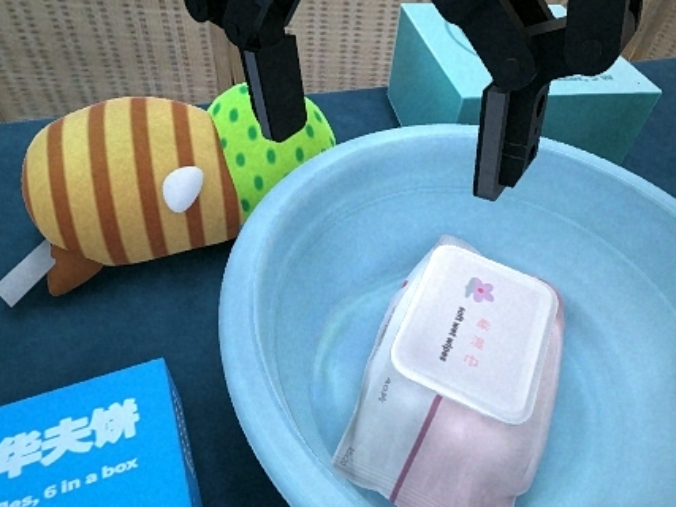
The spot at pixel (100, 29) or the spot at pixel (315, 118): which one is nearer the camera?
spot at pixel (315, 118)

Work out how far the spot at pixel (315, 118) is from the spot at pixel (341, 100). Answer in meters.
0.174

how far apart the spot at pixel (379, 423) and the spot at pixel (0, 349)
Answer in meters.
0.222

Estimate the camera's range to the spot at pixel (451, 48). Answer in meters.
0.380

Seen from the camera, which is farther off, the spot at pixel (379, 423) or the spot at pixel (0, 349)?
spot at pixel (0, 349)

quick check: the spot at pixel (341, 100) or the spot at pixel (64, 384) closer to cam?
spot at pixel (64, 384)

